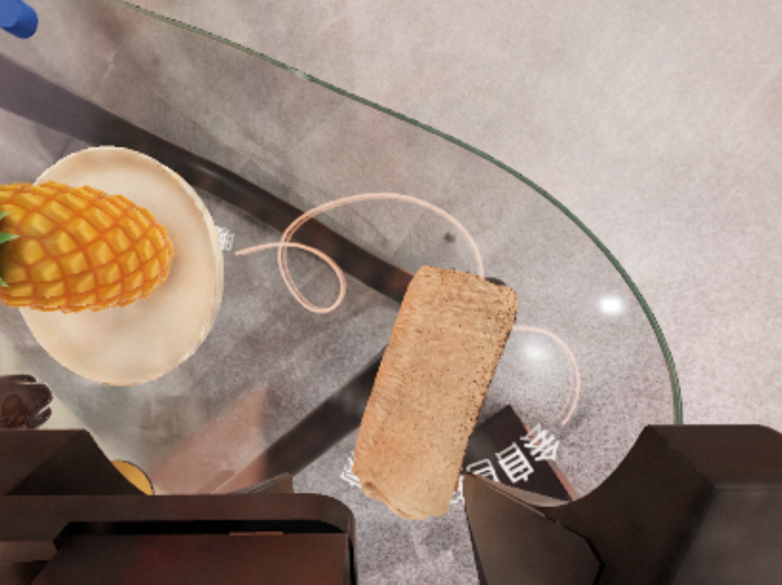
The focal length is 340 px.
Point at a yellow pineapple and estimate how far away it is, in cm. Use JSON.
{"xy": [43, 268], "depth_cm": 19.8}
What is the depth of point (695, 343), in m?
0.63
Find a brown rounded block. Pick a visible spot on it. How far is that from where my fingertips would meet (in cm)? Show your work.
Where the fingertips would meet: pixel (377, 482), depth ≈ 14.8 cm
Brown rounded block: pixel (392, 436), depth ≈ 23.9 cm
Forward = object depth - fingertip depth = 23.9 - 14.8 = 9.1 cm
Right of the fingertips ≈ 0.8 cm
Down from the fingertips ≈ 1.9 cm
Total distance = √(forward² + right² + down²) = √(9.1² + 0.8² + 1.9²) = 9.3 cm
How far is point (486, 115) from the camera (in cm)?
62.9
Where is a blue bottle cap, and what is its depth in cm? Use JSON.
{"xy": [12, 6], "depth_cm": 28.7}
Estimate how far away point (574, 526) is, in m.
0.07
